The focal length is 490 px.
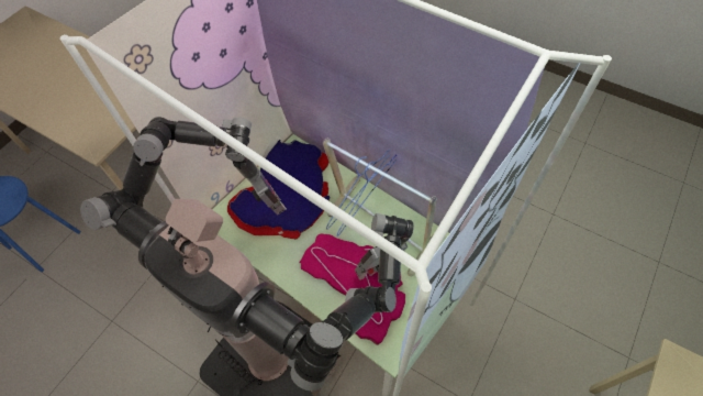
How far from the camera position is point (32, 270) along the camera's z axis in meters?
2.81

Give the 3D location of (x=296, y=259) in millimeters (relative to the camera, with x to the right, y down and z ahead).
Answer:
(-224, 246, 1993)

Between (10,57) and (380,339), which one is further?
(10,57)

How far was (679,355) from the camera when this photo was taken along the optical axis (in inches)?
69.20

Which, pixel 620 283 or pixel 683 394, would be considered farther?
pixel 620 283

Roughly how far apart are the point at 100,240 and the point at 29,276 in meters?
0.41

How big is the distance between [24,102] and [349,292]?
2.05 m

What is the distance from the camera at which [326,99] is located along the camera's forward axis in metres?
1.87

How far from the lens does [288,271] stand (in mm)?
1967

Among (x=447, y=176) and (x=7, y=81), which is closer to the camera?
(x=447, y=176)

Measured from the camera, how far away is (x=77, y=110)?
7.988 ft

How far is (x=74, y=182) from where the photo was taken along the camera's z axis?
311.3 cm

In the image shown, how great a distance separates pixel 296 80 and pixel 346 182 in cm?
50.7

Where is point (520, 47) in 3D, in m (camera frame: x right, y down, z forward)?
(0.405, -0.360, 1.185)

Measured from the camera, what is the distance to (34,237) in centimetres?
292.0

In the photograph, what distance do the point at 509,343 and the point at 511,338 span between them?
0.03 meters

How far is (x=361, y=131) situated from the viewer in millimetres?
1893
